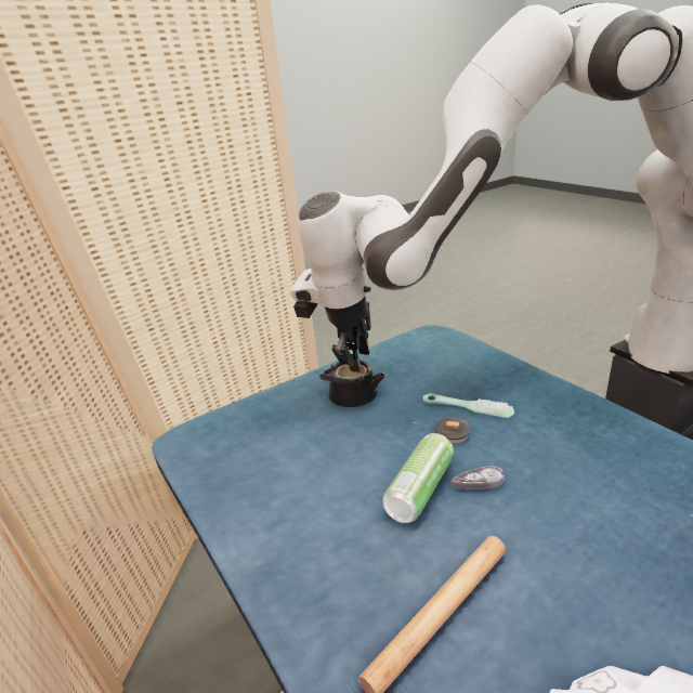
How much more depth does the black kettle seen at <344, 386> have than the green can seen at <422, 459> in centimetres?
Close to 21.0 centimetres.
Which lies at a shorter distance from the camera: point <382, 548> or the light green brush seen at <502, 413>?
Point <382, 548> is closest.
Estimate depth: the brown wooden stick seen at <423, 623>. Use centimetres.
I'd say 56.9 centimetres.
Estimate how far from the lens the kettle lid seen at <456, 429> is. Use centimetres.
Depth: 87.5 centimetres.
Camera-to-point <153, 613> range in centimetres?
I'd say 140.0 centimetres.
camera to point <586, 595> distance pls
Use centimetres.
It's about 61.0 centimetres away.
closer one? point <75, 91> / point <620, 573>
It looks like point <620, 573> is nearer.
